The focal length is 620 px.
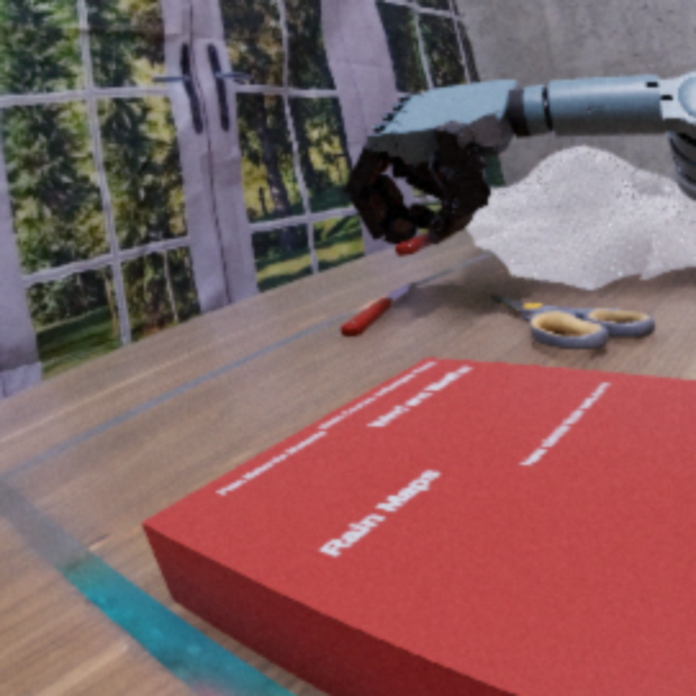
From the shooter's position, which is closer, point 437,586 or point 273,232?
point 437,586

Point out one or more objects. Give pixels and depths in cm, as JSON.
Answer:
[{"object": "bubble wrap", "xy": [612, 250], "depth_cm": 50.7}, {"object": "red book", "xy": [476, 525], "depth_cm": 15.8}, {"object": "scissors", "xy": [594, 319], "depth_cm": 39.4}]

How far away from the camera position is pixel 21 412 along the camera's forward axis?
1.748ft

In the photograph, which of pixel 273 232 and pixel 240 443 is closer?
pixel 240 443

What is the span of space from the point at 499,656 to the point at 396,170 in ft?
1.662

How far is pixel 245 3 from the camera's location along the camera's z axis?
805mm

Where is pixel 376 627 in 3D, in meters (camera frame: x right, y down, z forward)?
(0.007, 0.061, 0.126)

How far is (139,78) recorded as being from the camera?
27.31 inches

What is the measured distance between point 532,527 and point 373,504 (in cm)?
5.0

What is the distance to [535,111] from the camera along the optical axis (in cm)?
45.0

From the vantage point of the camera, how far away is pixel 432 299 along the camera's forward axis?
60.4cm

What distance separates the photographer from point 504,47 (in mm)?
1274

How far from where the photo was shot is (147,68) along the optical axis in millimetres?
701

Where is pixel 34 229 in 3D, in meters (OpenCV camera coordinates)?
(-0.342, -0.139, 0.617)

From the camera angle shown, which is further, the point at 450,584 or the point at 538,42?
the point at 538,42

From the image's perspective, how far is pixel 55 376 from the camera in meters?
0.658

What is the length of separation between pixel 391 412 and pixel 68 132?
57.8cm

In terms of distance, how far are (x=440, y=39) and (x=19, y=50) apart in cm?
88.3
